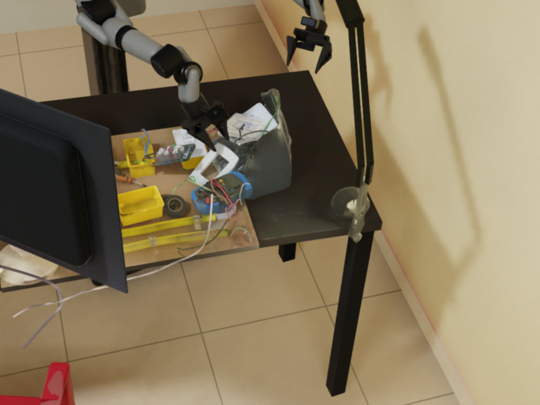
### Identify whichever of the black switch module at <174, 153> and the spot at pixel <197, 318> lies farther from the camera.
The spot at pixel <197, 318>.

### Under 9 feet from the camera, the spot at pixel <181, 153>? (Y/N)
Y.

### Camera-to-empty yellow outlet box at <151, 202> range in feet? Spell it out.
Seven feet.

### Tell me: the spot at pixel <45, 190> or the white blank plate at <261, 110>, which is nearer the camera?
The spot at pixel <45, 190>.

